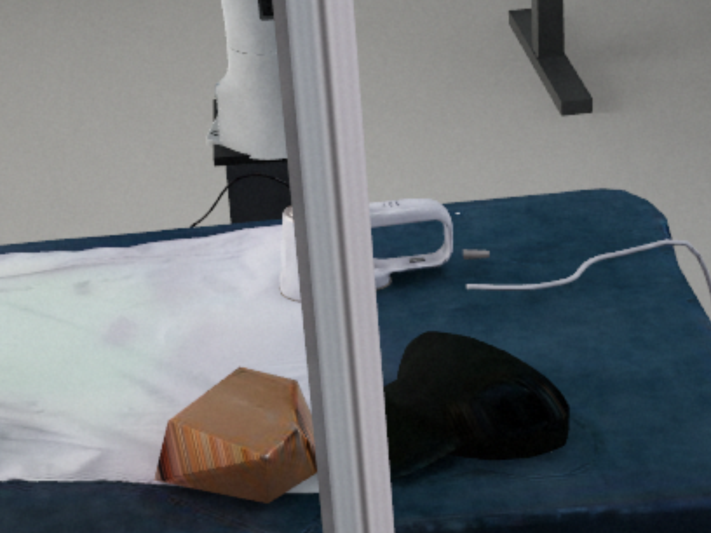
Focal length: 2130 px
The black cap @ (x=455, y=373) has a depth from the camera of 2.10 meters.
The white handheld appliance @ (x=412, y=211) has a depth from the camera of 2.41 meters.
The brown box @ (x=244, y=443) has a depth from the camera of 2.03 meters.
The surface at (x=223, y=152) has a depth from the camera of 2.78 meters.
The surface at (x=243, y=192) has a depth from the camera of 2.78 meters.
